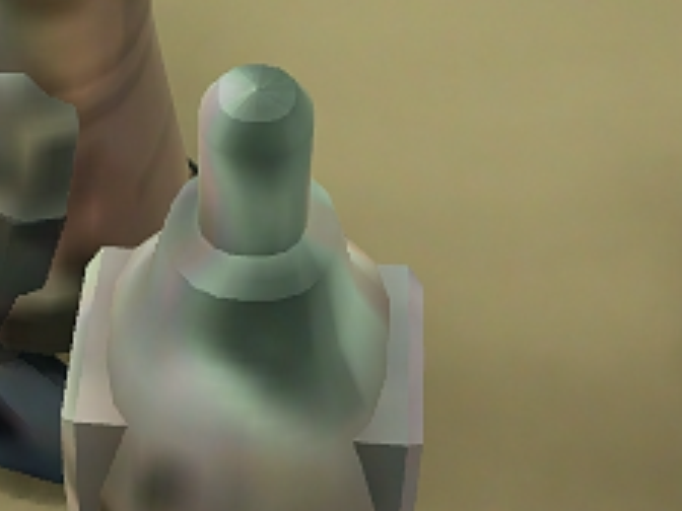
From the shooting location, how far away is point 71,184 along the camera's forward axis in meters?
0.133

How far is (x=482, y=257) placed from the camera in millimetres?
168

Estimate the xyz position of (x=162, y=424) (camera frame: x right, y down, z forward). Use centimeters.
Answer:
(-0.8, 0.8, 8.5)

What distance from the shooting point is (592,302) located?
16.4cm

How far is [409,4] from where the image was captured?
197 millimetres

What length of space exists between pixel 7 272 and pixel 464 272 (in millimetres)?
48

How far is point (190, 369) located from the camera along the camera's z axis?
8.5 centimetres

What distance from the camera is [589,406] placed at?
155mm

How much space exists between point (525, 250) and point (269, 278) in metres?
0.088

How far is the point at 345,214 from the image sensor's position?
17.1 centimetres

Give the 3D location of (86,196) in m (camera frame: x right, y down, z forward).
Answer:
(-0.018, -0.004, 0.133)

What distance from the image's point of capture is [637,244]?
0.171 metres

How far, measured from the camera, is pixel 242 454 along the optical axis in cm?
8.4

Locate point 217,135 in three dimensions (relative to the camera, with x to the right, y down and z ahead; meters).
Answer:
(-0.005, -0.005, 0.080)
